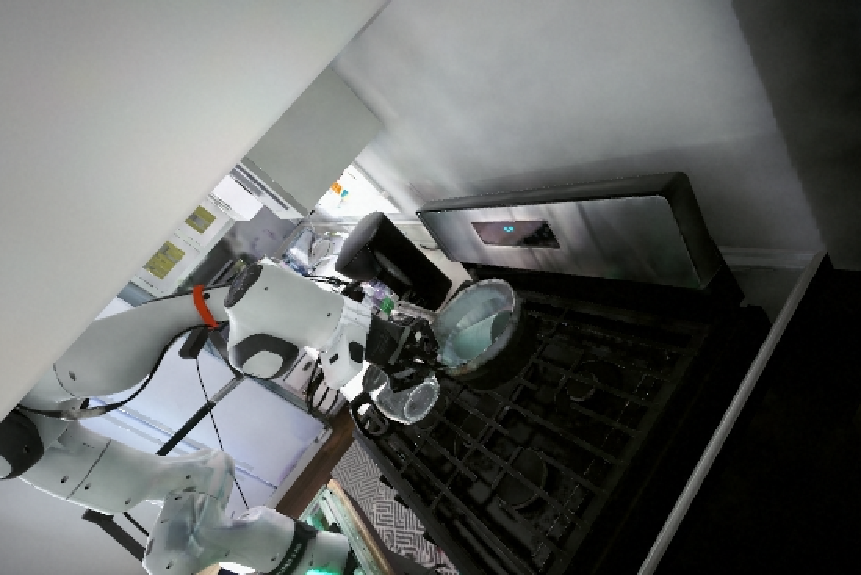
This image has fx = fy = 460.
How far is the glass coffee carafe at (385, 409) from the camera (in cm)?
104.1
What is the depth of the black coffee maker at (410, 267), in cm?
139.2
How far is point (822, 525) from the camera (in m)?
0.819
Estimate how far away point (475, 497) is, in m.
0.893
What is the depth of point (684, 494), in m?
0.589
